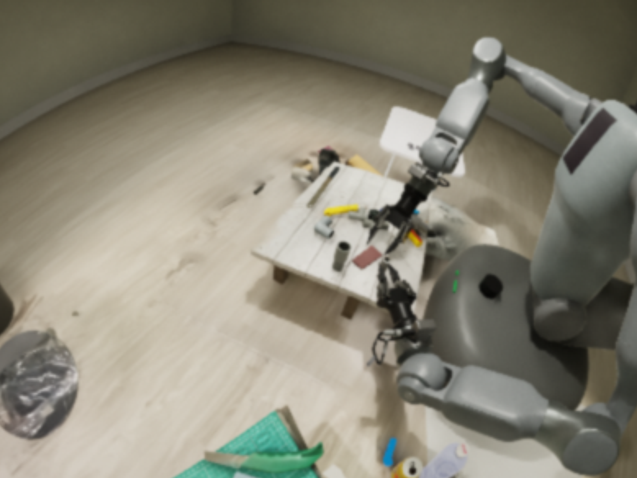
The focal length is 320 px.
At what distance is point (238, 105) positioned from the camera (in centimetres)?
191.4

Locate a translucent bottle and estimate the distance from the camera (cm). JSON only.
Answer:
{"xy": [441, 467], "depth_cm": 53.7}

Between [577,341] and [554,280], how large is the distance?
262 mm

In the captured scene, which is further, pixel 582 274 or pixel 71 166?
pixel 71 166

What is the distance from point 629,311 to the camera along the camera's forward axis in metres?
0.307

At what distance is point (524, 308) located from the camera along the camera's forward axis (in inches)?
29.03

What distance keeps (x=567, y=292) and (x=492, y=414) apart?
35.3cm

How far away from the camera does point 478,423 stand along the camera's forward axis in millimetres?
427

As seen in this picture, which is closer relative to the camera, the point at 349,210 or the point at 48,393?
the point at 48,393

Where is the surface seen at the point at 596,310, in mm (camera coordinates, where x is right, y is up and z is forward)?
(681, -155, 563)

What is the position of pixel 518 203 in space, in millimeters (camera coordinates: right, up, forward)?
(1174, 217, 1635)

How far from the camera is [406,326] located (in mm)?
611

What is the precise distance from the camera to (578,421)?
12.40 inches

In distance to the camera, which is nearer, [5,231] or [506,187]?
[5,231]

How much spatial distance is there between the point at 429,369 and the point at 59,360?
33.71 inches

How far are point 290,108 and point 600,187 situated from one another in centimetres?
184.7

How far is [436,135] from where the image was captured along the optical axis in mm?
765

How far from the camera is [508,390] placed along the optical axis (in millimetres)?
432
